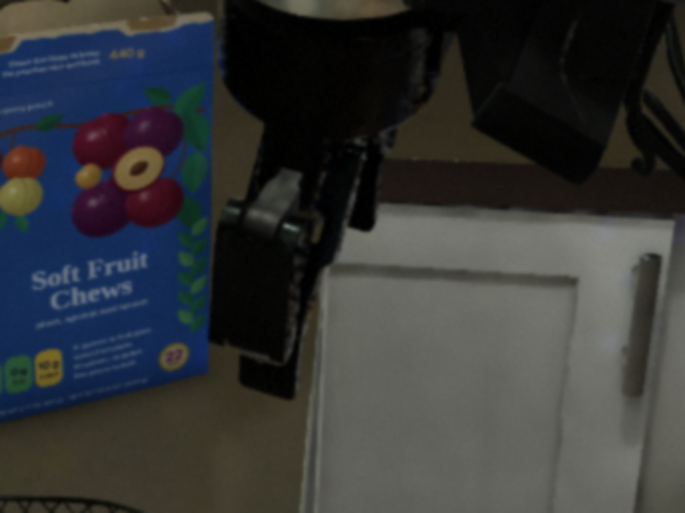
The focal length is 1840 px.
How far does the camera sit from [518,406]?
153.7cm

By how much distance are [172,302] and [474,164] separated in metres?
0.374

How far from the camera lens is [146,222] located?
1.071 m

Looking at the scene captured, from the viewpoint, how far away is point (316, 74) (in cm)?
57.3

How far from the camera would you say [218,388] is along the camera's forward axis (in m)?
1.137

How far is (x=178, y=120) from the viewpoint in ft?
3.426

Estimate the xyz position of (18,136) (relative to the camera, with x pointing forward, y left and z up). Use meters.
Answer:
(1.009, 0.179, 0.066)

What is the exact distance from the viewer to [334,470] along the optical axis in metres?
1.578

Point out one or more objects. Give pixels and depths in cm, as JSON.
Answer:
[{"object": "blue box", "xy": [6, 158], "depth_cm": 101.2}]

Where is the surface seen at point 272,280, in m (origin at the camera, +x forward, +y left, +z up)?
(0.590, 0.022, -0.008)

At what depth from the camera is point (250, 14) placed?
57.0 cm

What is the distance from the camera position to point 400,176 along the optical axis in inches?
55.70

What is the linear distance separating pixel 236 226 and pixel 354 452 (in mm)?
1000

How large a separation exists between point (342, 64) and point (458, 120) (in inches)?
35.43

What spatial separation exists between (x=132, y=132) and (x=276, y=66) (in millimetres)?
470
